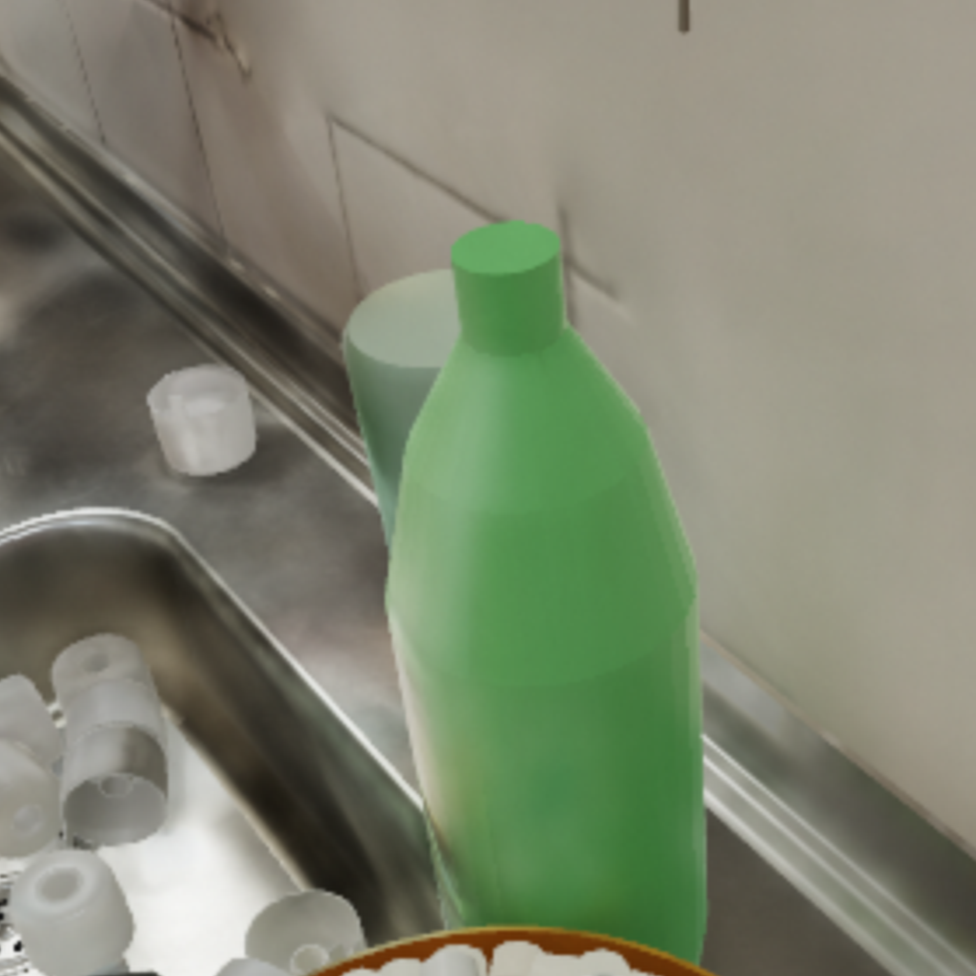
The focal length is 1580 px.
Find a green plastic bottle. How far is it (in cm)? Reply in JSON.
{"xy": [564, 488], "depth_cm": 41.5}
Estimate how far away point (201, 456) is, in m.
0.863
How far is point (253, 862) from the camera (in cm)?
81.2
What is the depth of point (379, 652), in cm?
75.3
